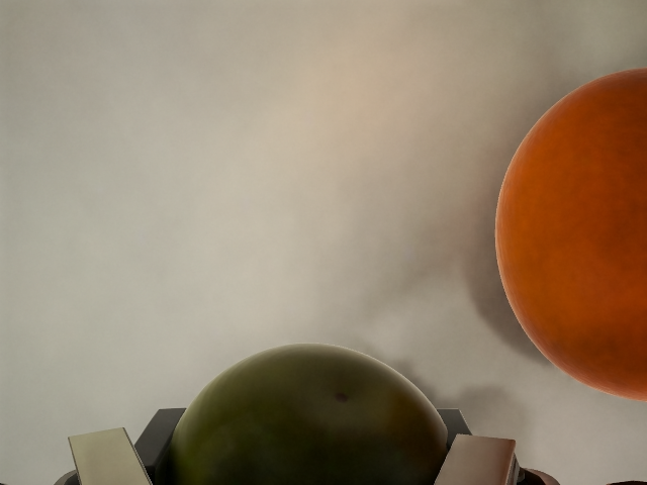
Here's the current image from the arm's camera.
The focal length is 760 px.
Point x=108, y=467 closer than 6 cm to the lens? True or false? false
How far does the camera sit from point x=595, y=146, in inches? The depth is 5.9 in.
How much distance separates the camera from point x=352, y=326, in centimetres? 21.3 cm.
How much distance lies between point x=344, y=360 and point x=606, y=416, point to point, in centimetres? That's roughly 10.1 cm.
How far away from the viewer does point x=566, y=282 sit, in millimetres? 151 mm.
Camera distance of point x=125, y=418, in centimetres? Point x=125, y=418 sits about 21.5 cm away.
